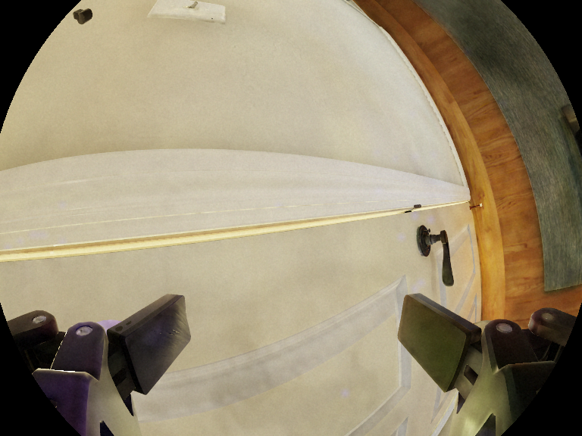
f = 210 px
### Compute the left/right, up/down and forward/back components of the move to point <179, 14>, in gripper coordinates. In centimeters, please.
Left by 16.7 centimeters, up by 34.9 centimeters and forward by 7.8 centimeters

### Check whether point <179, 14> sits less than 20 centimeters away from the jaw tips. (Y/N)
N

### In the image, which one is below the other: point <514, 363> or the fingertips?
Point <514, 363>

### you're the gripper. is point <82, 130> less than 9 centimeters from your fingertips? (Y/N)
N

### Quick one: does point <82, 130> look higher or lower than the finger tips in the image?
Higher

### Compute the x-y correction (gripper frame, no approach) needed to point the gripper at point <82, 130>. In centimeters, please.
Left by 18.6 centimeters and up by 12.0 centimeters

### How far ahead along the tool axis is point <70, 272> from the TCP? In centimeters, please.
0.7 centimeters

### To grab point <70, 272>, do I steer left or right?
Left

